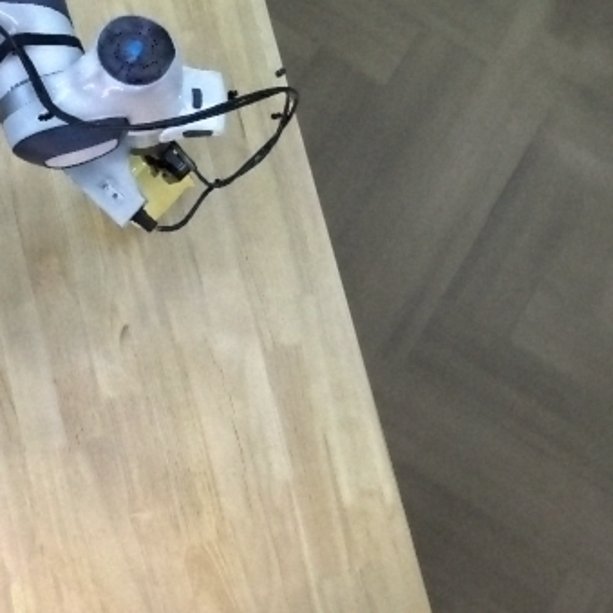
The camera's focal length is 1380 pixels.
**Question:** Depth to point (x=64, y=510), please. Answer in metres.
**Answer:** Roughly 1.7 meters.

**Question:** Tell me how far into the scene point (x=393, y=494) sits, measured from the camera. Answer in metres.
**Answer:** The camera is 1.7 meters from point (x=393, y=494).

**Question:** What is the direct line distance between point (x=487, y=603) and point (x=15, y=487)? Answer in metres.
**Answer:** About 1.0 meters, straight-line.

